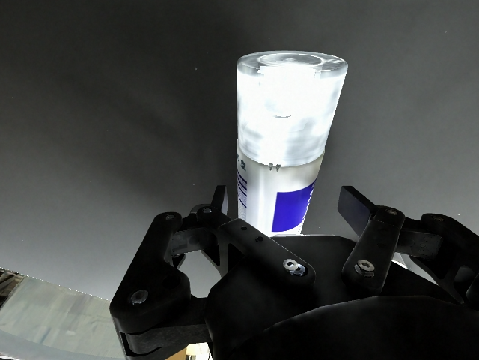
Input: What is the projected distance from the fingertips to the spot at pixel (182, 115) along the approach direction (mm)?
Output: about 15 mm
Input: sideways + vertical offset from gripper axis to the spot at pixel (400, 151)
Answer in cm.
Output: right: 10.9 cm, up: 2.6 cm
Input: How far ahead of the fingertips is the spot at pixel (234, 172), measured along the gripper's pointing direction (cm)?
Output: about 3.4 cm
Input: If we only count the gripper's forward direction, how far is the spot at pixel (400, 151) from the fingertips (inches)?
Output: about 1.0 in
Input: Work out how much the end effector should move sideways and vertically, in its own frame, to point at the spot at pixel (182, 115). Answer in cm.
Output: left: 7.9 cm, up: 5.7 cm
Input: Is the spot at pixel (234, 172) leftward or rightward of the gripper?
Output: left
